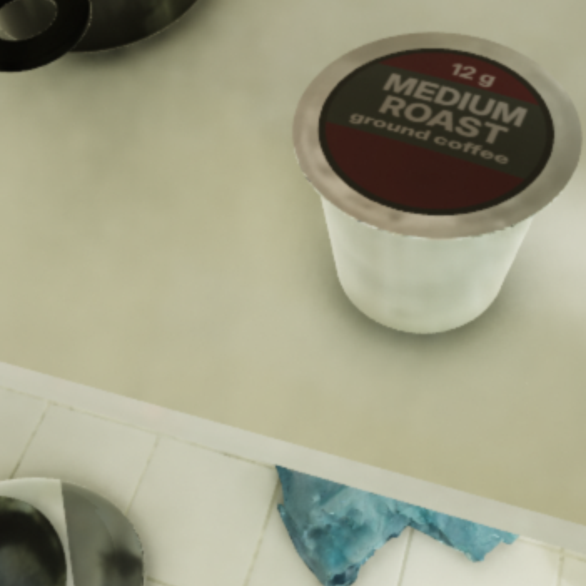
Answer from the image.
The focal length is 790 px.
Of pixel x=511, y=139 and pixel x=114, y=444, which is a longer way from the camera?
=> pixel x=114, y=444
Which lies at a shorter distance from the camera: pixel x=339, y=329 or pixel x=321, y=167?
=> pixel x=321, y=167
I wonder if the small coffee pod at x=429, y=224 is further away from the camera than pixel x=154, y=416. Yes or no?
=> No
Is pixel x=209, y=414 out past 80 mm from the camera? Yes or no?
=> Yes
Based on this photo, what's the distance between pixel x=453, y=364 and the small coffee pod at x=429, y=224 (mm)? Number only.
=> 46
